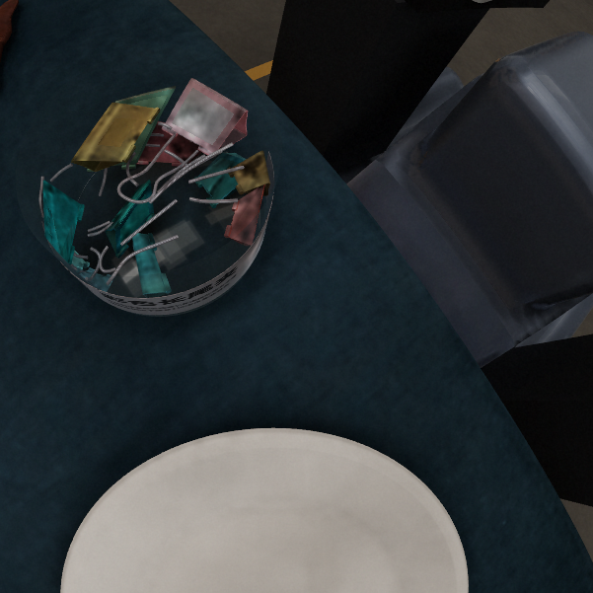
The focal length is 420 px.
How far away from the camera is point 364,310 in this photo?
0.670 ft

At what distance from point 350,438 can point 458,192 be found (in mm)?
275

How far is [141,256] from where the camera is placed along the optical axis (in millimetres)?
155

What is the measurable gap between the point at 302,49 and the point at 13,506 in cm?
48.8

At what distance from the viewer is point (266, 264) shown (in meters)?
0.20

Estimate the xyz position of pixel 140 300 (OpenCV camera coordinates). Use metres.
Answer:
(-0.059, 0.001, 0.150)

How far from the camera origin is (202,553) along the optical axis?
0.16 m

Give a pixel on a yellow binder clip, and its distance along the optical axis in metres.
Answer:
(107, 142), 0.151 metres

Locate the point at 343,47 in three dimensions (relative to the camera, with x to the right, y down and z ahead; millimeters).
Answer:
(46, -246, 359)

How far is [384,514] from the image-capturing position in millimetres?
175

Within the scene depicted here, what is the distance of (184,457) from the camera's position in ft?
0.52

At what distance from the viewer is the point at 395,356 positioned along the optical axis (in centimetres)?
20.2

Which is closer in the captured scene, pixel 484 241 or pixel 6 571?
pixel 6 571

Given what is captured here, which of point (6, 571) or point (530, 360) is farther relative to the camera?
point (530, 360)

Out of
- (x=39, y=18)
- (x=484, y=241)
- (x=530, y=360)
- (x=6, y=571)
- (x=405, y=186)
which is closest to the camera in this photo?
(x=6, y=571)

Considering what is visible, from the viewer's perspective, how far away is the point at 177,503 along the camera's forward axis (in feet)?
0.53

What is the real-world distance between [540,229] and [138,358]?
316mm

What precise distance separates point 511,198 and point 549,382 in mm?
201
